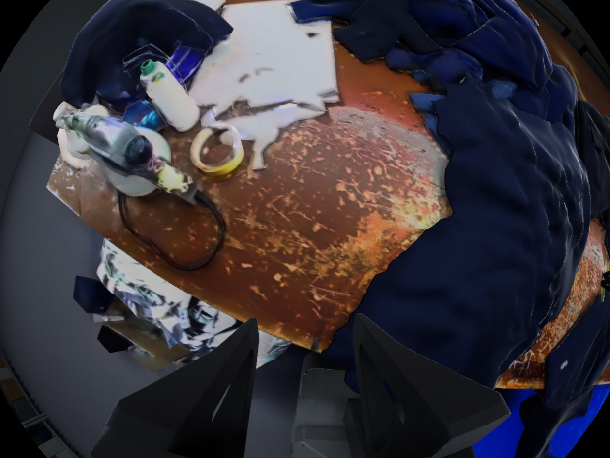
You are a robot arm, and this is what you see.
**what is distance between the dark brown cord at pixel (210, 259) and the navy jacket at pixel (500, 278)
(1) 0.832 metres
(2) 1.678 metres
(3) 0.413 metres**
(3) 0.413 metres

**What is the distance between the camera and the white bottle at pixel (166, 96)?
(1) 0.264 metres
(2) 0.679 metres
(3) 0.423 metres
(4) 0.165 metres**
(1) 0.264 metres

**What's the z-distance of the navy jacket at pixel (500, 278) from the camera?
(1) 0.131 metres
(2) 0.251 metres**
(2) 0.251 metres

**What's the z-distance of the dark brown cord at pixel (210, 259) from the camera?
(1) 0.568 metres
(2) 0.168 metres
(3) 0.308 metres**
(3) 0.308 metres

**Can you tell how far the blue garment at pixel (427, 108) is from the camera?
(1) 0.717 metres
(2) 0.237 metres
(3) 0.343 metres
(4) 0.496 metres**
(3) 0.343 metres

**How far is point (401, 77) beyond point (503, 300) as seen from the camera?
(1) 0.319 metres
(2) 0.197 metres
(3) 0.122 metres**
(3) 0.122 metres

